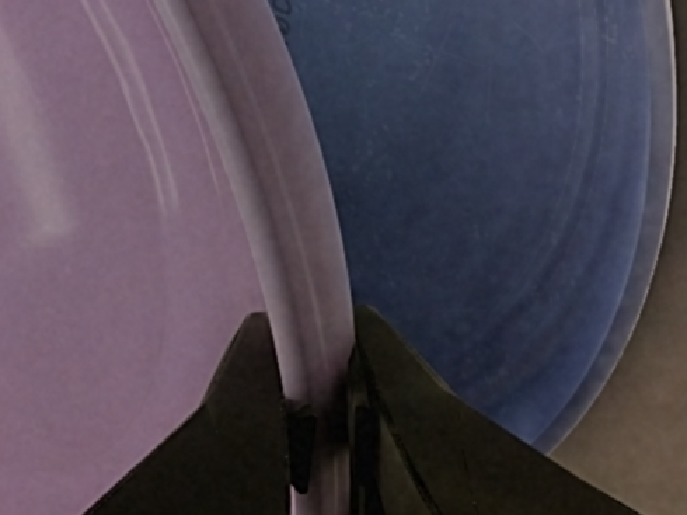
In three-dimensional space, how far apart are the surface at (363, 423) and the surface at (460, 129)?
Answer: ~11.0 centimeters
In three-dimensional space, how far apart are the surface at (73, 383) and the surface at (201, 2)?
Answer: ~9.5 centimeters
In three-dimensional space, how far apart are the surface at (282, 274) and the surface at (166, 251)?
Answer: ~5.2 centimeters
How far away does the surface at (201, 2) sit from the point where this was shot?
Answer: ~11.7 centimeters
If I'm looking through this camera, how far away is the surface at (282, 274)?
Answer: ~12.3 centimeters
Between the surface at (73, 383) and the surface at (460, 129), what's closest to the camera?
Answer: the surface at (73, 383)
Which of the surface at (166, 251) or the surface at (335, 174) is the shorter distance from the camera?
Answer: the surface at (166, 251)
